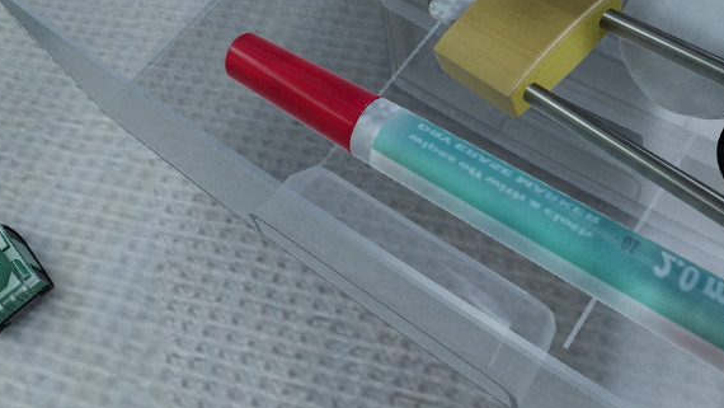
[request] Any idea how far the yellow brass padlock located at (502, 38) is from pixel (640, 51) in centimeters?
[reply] 3.2 cm
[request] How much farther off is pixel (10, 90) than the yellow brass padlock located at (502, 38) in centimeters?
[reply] 23.2 cm
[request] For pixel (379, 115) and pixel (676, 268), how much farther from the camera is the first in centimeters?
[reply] 2.4 cm
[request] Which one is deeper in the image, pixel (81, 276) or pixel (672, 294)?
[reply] pixel (81, 276)
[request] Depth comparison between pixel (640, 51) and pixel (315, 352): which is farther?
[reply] pixel (315, 352)
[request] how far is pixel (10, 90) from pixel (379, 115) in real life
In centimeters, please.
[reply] 31.7 cm
